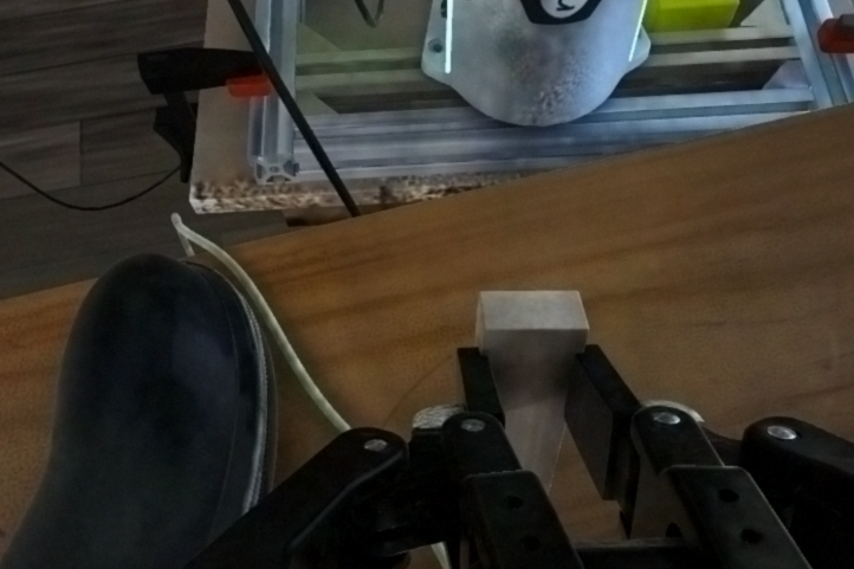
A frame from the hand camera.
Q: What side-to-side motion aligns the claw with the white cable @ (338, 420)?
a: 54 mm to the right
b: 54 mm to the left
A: b
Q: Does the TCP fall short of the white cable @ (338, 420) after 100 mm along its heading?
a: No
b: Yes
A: a
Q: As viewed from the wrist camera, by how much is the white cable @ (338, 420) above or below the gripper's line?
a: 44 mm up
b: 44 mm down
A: b
